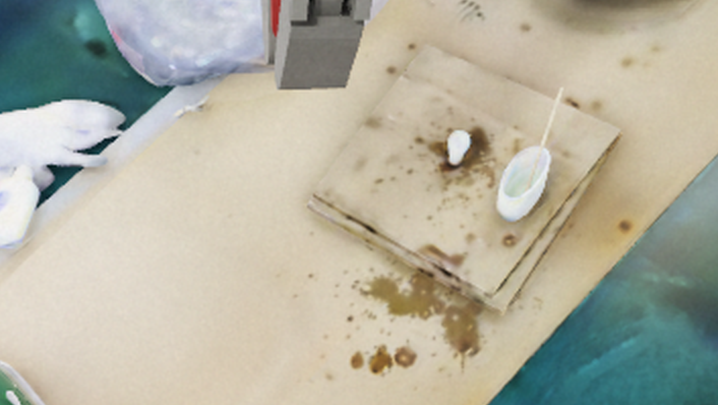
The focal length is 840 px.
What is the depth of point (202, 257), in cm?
59.0
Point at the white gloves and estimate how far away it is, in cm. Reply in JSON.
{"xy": [33, 133], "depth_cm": 65.3}
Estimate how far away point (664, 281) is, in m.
0.535
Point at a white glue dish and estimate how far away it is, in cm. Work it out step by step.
Pixel: (519, 171)
Opposite edges: (513, 221), (531, 146)
Apparent size = √((531 − 513)² + (221 − 146)²) = 77 px
True size ≈ 5.0 cm
Distance = focal length × true size ÷ apparent size = 840 × 5.0 ÷ 77 = 54.5 cm
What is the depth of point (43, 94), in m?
0.701
